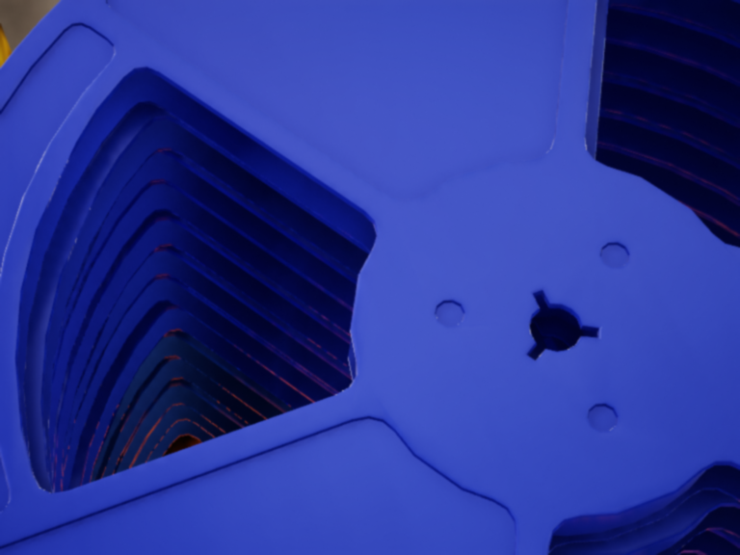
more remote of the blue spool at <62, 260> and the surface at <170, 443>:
The surface at <170, 443>
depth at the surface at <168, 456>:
473 mm
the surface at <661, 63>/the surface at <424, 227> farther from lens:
The surface at <661, 63>
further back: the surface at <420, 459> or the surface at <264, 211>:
The surface at <264, 211>
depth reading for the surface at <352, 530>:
467 mm
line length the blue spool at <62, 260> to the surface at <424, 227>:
97 mm
